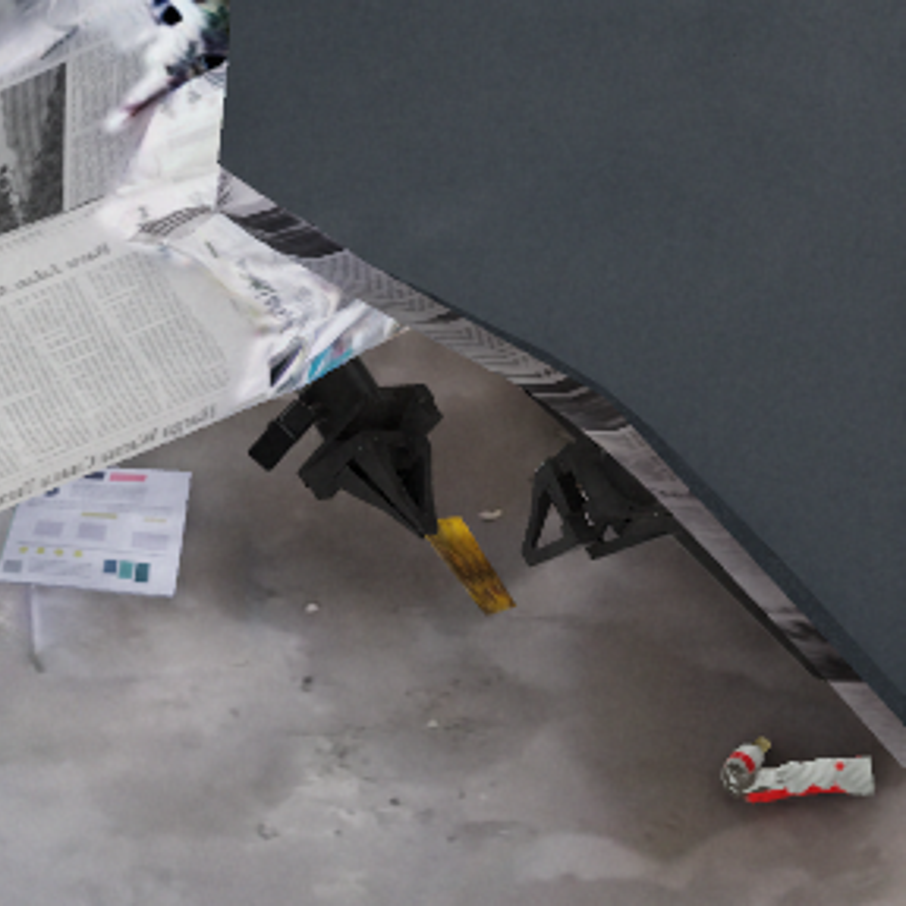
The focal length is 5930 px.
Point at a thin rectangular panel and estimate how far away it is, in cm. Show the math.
Pixel: (460, 539)
Edges: (437, 519), (499, 612)
Size in the image = sqrt((499 - 437)^2 + (612 - 519)^2) = 112 px
Real size: about 8.6 cm
Depth = focal length * real size / size in the image = 5930 * 8.6 / 112 = 455.3 cm
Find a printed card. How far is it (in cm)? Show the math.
Pixel: (139, 542)
Edges: (9, 519), (181, 535)
Size in the image = sqrt((181 - 9)^2 + (535 - 519)^2) = 173 px
Real size: about 13.8 cm
Depth = focal length * real size / size in the image = 5930 * 13.8 / 173 = 473.0 cm
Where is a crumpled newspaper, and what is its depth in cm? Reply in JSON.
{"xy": [338, 344], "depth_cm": 407.9}
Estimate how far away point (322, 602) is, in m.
4.567
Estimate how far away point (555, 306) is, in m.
3.814
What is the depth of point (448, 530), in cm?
437.5
